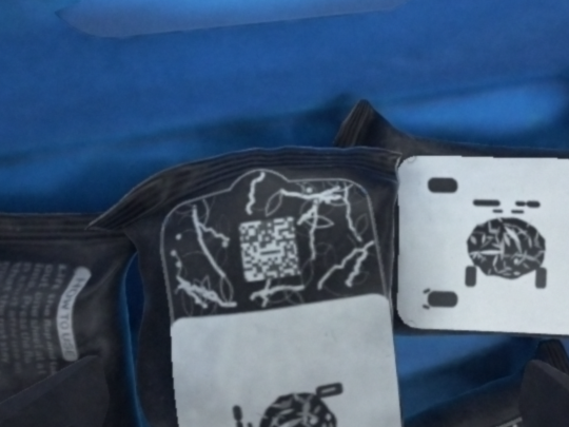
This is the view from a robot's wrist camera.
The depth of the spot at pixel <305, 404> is 11.2 cm.
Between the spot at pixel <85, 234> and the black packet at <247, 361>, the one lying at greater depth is the spot at pixel <85, 234>.
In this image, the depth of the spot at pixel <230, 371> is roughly 11.1 cm.
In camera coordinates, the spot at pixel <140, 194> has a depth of 12.3 cm.
